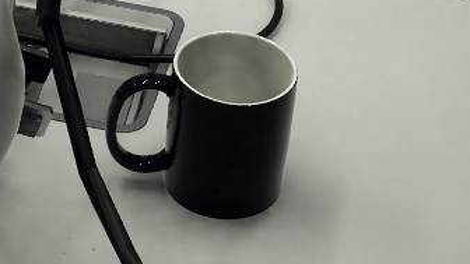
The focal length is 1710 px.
- Do you know how wide the black cup at x=232, y=178 is? In m, please.
= 0.120
- So how far away from us is the black cup at x=232, y=178 in this picture? In m, please.
= 1.107
